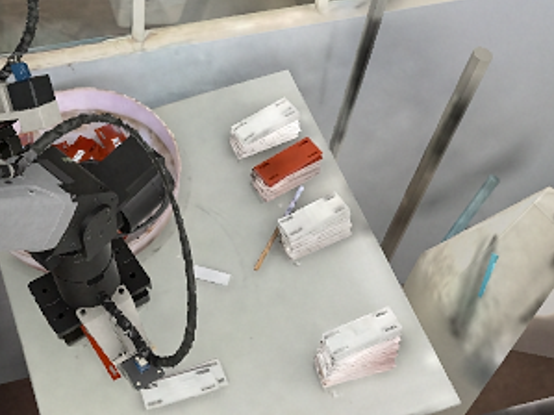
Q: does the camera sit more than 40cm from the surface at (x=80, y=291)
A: yes
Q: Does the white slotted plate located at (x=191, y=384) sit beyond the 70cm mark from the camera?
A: yes
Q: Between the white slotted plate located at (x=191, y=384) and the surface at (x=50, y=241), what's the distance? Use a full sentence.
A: A straight line from the white slotted plate located at (x=191, y=384) to the surface at (x=50, y=241) would be 30.0cm long.
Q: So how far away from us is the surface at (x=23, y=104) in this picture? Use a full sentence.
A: By my estimate, the surface at (x=23, y=104) is 89.6cm from the camera.
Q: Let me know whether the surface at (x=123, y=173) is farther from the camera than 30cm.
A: yes
